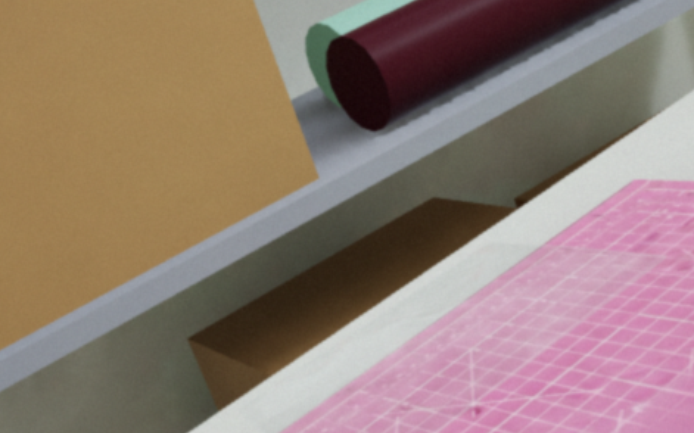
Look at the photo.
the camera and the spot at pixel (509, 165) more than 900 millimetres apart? yep
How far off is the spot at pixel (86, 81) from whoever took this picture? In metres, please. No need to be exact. I'd say 0.93 metres.
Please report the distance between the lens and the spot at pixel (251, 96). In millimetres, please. Around 1013 millimetres.
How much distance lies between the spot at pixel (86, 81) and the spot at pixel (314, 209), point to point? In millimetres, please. roughly 232 millimetres
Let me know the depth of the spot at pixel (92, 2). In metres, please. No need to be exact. 0.93 metres or so.
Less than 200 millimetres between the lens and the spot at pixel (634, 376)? nope
